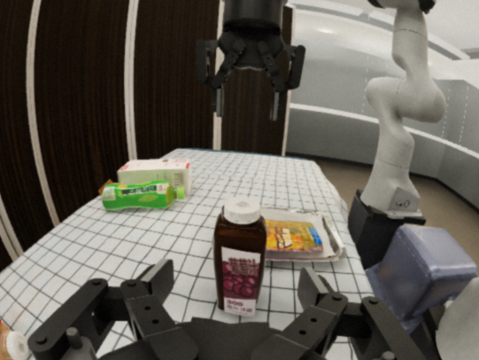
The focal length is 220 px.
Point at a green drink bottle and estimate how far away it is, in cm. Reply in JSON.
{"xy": [131, 197], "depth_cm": 49.3}
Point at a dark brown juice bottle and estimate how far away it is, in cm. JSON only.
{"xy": [240, 286], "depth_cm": 25.1}
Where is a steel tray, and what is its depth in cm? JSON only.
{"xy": [339, 249], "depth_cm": 39.0}
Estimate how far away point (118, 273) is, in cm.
32.2
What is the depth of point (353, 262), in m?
0.38
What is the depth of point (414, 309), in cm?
34.6
